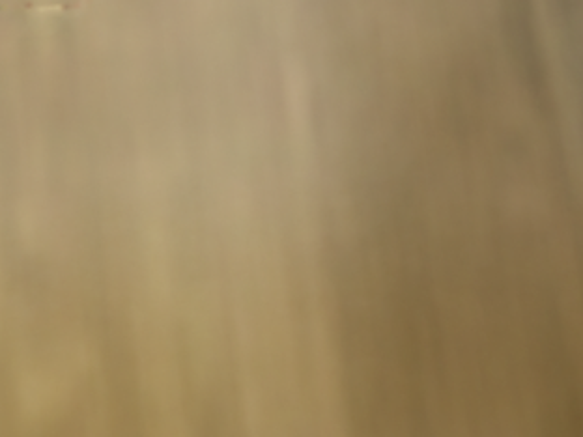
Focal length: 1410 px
| depth of the surface at (146, 81) (cm) | 20.7 |
| estimated depth of the surface at (83, 4) (cm) | 20.9 |
| viewer distance to the surface at (367, 111) (cm) | 20.9 |
